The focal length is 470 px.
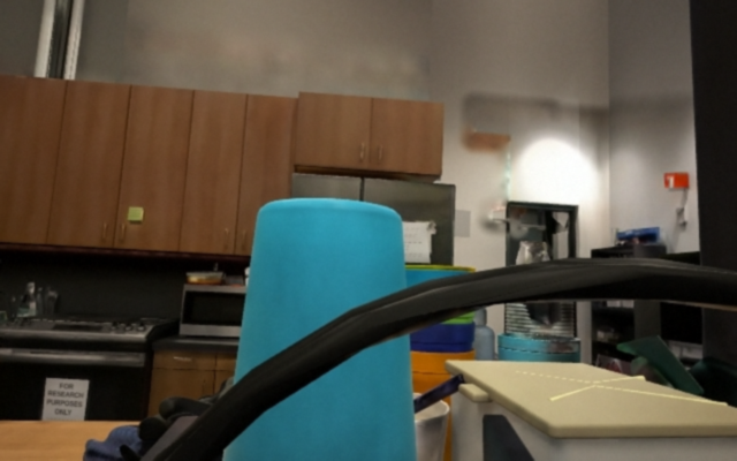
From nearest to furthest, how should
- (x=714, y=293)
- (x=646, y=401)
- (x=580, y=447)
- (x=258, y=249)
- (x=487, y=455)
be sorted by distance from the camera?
(x=714, y=293), (x=487, y=455), (x=258, y=249), (x=580, y=447), (x=646, y=401)

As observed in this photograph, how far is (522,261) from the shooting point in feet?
2.10

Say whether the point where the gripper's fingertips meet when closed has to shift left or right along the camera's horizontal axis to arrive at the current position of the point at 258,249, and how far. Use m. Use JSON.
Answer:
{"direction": "left", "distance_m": 0.030}

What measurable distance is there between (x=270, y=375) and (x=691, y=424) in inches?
8.60

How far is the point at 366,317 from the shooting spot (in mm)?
65

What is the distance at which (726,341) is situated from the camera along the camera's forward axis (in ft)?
2.80

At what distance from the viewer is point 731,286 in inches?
2.40

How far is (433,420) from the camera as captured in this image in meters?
0.32

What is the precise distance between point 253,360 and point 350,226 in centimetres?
5.3

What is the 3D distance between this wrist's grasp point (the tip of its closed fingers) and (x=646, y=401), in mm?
172

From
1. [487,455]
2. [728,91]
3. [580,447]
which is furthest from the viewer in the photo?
[728,91]

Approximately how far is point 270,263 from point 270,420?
0.05m

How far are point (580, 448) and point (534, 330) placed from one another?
14.16 inches

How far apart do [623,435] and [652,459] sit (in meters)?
0.02

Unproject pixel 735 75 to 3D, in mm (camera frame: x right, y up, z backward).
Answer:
(686, 289, -880)

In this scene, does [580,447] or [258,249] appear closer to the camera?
[258,249]

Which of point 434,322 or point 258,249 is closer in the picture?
point 434,322

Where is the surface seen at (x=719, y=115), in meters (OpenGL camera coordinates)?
(0.671, 0.219, -0.900)

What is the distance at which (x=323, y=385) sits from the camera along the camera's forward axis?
14.1 cm

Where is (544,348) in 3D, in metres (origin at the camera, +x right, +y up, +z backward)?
(0.169, -0.114, -0.453)

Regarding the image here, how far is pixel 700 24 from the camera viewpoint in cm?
95.0

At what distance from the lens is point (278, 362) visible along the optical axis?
0.223 feet

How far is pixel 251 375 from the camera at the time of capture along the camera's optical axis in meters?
0.07

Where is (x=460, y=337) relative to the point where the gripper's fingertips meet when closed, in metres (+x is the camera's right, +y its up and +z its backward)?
(0.094, -0.035, -0.287)

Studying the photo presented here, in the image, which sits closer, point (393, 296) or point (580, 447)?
point (393, 296)

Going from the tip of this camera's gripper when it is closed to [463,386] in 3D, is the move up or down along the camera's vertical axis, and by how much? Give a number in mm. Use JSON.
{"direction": "down", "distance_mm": 28}

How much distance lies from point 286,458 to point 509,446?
0.208ft
